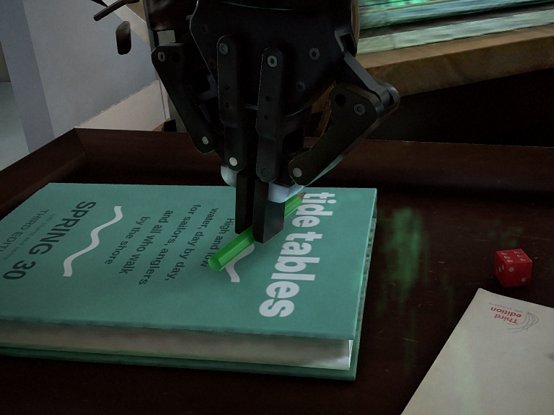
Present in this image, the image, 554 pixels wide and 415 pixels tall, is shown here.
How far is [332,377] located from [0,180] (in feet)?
1.02

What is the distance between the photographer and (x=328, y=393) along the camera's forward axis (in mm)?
289

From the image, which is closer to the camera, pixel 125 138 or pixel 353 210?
pixel 353 210

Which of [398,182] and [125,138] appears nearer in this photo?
[398,182]

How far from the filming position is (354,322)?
291mm

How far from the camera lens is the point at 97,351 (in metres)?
0.32

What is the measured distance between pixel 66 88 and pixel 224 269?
1998 millimetres

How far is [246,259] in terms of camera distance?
348mm

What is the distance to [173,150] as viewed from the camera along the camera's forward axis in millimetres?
526

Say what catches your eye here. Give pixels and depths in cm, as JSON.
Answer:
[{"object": "red die", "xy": [516, 272], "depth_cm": 34.9}, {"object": "green pencil", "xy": [225, 251], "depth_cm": 32.7}]

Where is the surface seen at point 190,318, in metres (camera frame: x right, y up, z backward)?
(-0.040, -0.052, -0.303)

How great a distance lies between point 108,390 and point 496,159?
0.30 metres

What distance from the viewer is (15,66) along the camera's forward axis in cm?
205.9

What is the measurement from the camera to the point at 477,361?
290 millimetres

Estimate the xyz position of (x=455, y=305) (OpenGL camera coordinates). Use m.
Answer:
(0.094, -0.052, -0.342)

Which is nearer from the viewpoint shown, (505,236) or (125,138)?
(505,236)

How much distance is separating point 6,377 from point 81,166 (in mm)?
252

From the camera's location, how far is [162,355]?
0.32m
